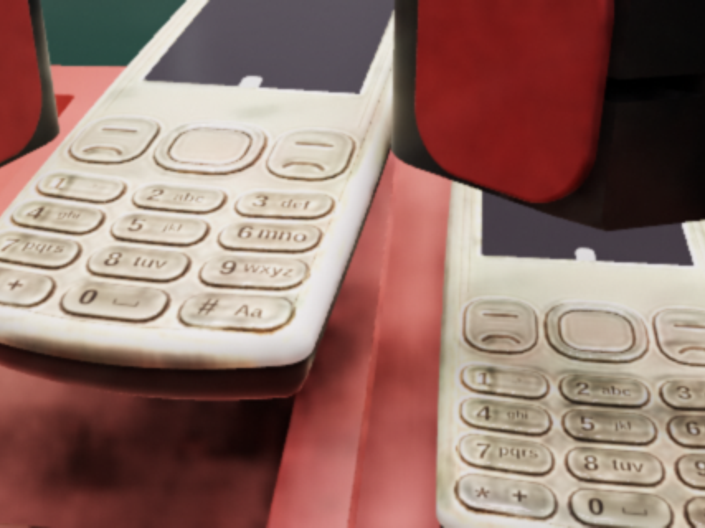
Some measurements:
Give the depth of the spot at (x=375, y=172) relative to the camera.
144 mm.
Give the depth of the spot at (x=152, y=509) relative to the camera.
150 mm.
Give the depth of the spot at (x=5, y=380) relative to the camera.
176 mm.
